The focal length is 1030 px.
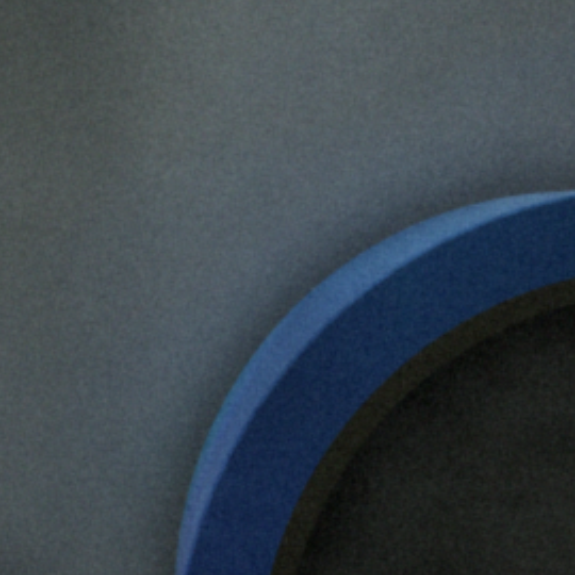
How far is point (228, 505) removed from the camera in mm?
102

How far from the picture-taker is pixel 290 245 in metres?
0.13

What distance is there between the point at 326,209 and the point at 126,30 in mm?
33

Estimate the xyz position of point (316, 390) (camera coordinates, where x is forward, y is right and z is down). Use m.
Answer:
(0.102, 0.003, 0.010)

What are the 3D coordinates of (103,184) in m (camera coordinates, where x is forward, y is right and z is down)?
(0.123, -0.022, -0.013)

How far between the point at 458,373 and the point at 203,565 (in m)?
0.04

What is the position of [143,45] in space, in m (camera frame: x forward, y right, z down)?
(0.123, -0.018, -0.030)

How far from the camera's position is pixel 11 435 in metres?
0.12

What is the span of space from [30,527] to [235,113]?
0.182ft

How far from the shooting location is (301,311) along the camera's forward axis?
0.388 ft

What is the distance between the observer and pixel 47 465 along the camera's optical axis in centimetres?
12.5

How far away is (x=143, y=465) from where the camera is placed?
0.415ft

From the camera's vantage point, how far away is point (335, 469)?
0.337 ft

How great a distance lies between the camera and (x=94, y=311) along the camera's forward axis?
0.12 meters

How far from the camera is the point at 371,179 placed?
0.13m
